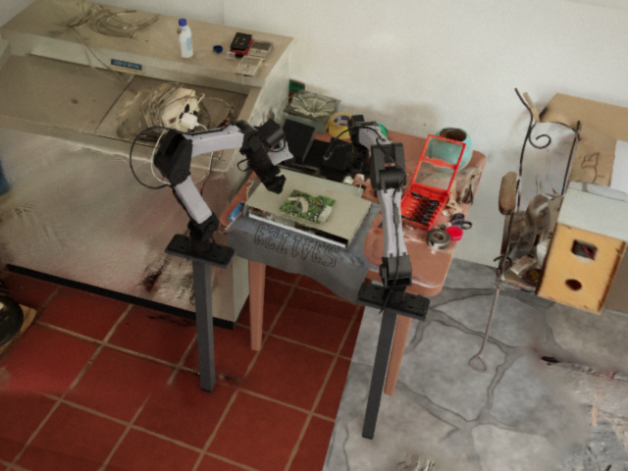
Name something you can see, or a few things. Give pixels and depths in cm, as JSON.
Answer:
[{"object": "grey cloth", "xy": [324, 265], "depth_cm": 243.1}, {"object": "box", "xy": [601, 213], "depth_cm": 252.3}, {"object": "red screwdriver case", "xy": [437, 157], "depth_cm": 270.4}, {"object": "green circuit board", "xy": [322, 208], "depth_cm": 251.4}]

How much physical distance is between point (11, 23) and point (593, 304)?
7.817ft

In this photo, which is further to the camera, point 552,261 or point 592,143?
point 592,143

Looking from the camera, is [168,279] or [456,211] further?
[168,279]

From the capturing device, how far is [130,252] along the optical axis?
2.94 metres

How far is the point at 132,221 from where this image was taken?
2.82m

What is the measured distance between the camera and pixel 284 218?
8.325 ft

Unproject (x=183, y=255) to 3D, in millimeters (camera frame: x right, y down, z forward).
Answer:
(-405, 63, 2374)

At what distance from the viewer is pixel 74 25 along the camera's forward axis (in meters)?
2.90

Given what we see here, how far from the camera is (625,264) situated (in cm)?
286.4

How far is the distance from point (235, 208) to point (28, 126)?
2.697 feet

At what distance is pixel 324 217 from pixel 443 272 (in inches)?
16.17

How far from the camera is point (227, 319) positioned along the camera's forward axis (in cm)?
303.3

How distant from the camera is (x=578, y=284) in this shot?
260.5cm

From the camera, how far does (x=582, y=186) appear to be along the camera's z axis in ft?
8.61

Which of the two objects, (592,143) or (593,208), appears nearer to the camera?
(593,208)

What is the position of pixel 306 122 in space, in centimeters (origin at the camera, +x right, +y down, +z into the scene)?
(-2.8, -43.0, 290.9)

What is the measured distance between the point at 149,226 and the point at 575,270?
150.4 centimetres
